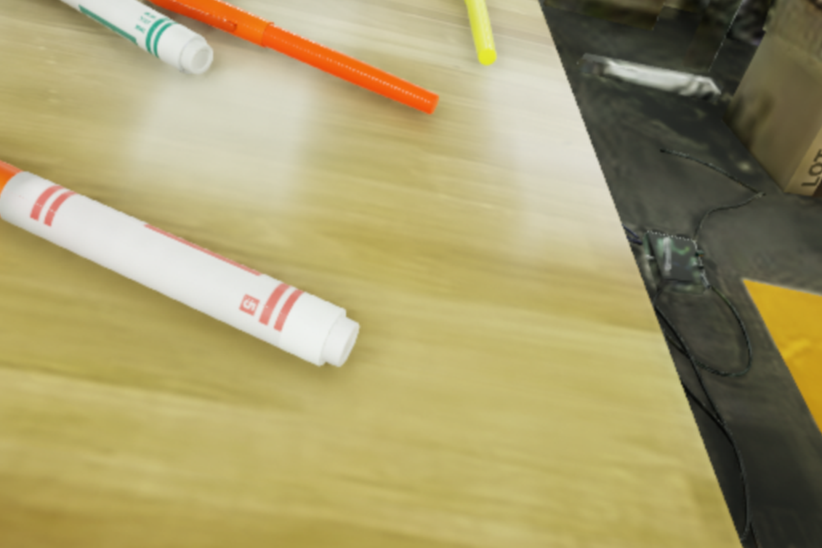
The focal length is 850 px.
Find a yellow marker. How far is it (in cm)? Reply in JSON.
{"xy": [476, 13], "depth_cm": 41.1}
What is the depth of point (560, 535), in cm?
18.4
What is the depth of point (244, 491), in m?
0.174
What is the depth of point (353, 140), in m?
0.302
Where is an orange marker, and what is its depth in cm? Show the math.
Location: (324, 53)
Edges: (264, 32), (435, 105)
Span in pixels = √((435 - 264)² + (105 - 32)²) = 186 px
True span ≈ 7.5 cm
Depth = focal length × true span / span in pixels = 850 × 7.5 / 186 = 34.3 cm
